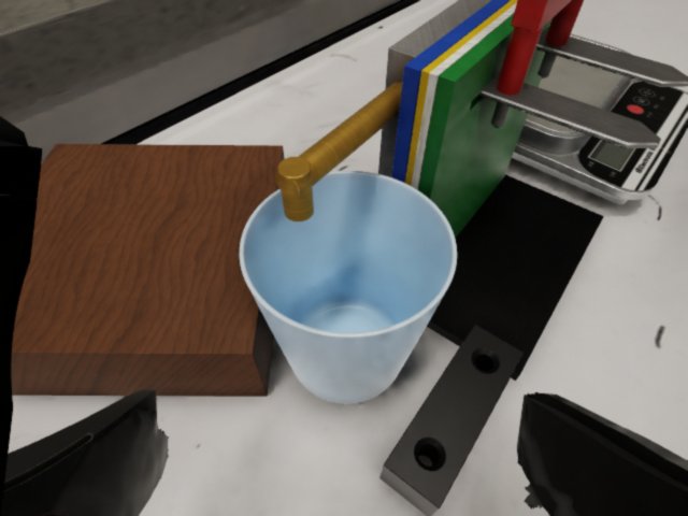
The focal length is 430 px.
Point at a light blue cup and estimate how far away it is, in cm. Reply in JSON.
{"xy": [349, 274], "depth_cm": 21.5}
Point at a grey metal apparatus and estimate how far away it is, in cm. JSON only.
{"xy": [498, 271], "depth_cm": 23.9}
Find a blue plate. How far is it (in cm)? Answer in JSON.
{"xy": [415, 65], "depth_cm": 14.0}
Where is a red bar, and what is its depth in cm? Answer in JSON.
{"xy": [530, 32], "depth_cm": 14.1}
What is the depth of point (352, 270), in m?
0.213
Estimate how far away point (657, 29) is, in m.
0.442
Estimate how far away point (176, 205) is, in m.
0.217
